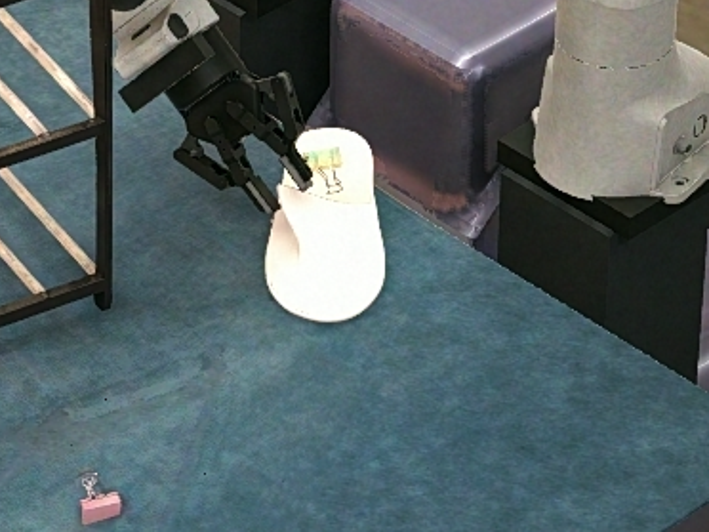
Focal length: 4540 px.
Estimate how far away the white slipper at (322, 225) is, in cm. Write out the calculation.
Actual span ≈ 9.8 cm
Endpoints: (273, 225), (379, 225)
Apparent span = 379 − 273 = 106 px
Depth = focal length × actual span ÷ apparent span = 4540 × 9.8 ÷ 106 = 419.7 cm
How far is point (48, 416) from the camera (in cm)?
400.7
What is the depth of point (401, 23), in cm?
444.2
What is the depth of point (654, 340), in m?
4.336
